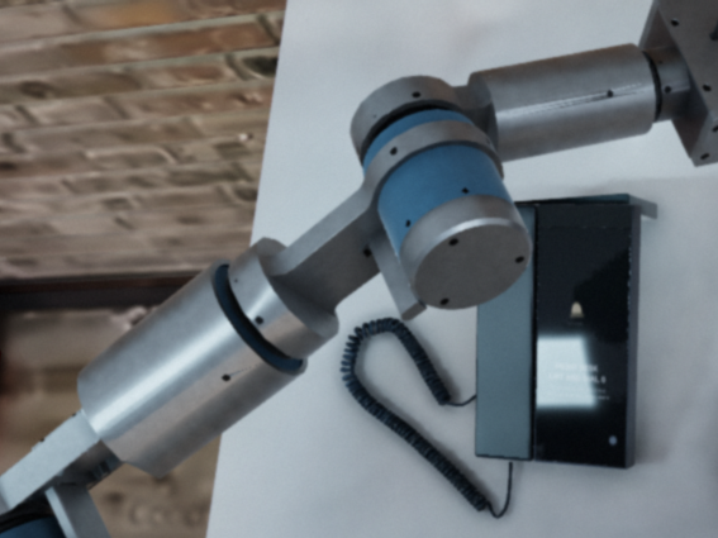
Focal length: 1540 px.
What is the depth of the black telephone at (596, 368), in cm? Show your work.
Physical size ≈ 19.6 cm
Opposite edges: (584, 196), (603, 468)
Size in the image = sqrt((603 - 584)^2 + (468 - 196)^2) = 273 px
Distance = focal length * physical size / size in the image = 1540 * 19.6 / 273 = 110.6 cm
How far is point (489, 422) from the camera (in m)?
1.147
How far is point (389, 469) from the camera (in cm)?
120.7
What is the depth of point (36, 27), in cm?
154.9
